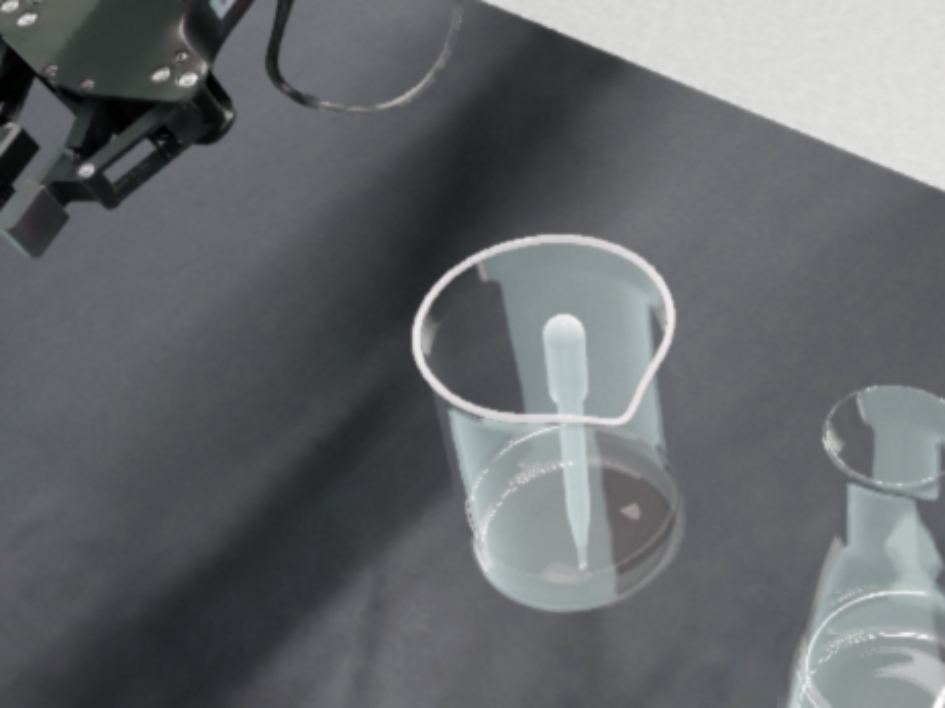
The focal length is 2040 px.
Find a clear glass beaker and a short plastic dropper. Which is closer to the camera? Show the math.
Clear glass beaker: at (545, 533), depth ≈ 74.7 cm
Short plastic dropper: at (572, 370), depth ≈ 67.6 cm
Compare the depths: 67.6 < 74.7
Closer to the camera: short plastic dropper
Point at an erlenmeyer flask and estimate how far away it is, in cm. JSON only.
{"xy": [892, 649], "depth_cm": 67.1}
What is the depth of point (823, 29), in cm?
228.2
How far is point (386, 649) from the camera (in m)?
0.78
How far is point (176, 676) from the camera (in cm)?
78.1
